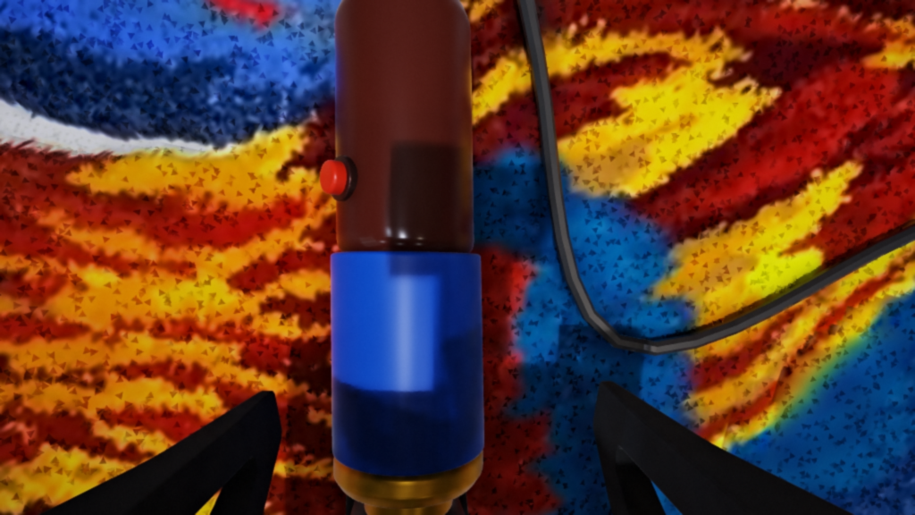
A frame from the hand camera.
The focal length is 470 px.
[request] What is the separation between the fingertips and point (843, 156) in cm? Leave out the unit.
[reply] 18.0
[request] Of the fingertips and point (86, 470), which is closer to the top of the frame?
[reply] the fingertips
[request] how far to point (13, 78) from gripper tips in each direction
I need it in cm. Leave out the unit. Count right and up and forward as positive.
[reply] -14.2, +6.7, +8.5
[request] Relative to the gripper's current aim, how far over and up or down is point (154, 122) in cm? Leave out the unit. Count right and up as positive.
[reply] -9.7, +5.3
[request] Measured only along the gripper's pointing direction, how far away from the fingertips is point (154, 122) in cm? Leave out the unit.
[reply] 8.2
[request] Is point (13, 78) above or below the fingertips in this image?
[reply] above
